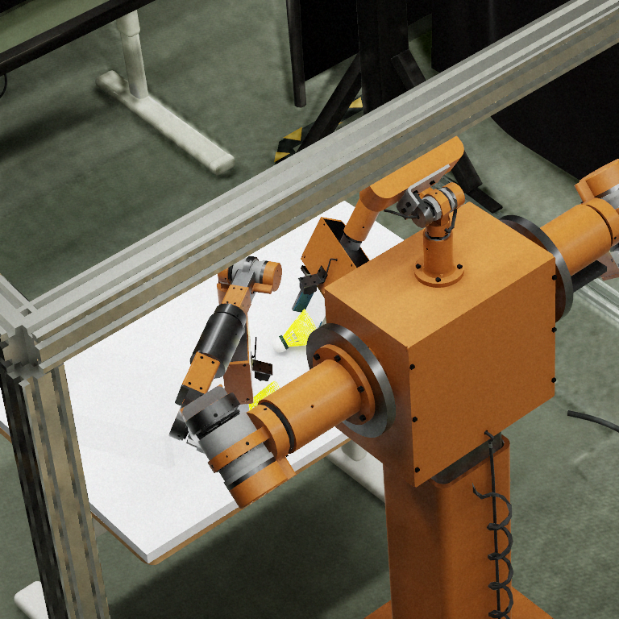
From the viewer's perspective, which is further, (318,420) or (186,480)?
(186,480)

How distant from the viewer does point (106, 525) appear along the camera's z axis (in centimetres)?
365.5

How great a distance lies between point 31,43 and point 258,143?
99.4 cm

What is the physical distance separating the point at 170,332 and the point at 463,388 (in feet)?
3.14

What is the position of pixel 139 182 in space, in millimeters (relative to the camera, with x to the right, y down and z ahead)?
(-393, -293, 5320)

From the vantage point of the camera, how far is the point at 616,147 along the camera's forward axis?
5.06m

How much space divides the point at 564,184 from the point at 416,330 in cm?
224.8

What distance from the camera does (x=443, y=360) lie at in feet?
10.05

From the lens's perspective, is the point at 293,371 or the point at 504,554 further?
the point at 293,371

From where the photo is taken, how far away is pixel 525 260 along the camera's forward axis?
3.12m

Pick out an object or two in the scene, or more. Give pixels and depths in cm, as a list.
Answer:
- yellow shuttlecock [281,345]: 389.6 cm

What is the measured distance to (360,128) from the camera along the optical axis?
1.95 metres

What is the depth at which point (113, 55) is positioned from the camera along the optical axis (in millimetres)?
5724

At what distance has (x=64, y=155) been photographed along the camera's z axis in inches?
213.38

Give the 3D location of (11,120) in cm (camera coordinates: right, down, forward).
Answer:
(-71.6, -45.4, 554.1)

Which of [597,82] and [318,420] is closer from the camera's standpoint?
[318,420]

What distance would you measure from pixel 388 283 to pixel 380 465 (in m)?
1.46

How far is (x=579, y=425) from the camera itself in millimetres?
4612
